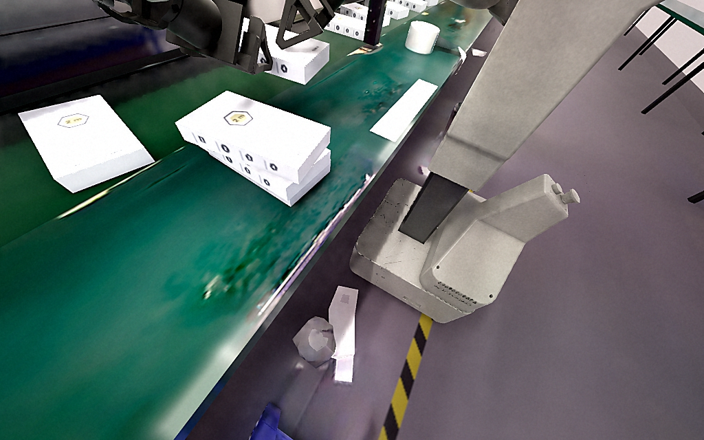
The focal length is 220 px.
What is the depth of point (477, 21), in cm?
123.5
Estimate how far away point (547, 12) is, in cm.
34.6
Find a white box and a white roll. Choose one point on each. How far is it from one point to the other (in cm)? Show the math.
White box: pixel (282, 137), depth ≈ 32.7 cm
White roll: pixel (418, 38), depth ≈ 80.3 cm
Gap in the image plane ≈ 63.1 cm
Depth gap = 80.3 − 32.7 = 47.6 cm
Distance = √(gap in the image plane² + depth gap²) = √(63.1² + 47.6²) = 79.0 cm
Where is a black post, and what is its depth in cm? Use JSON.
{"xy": [373, 9], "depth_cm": 70.6}
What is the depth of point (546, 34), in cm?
36.2
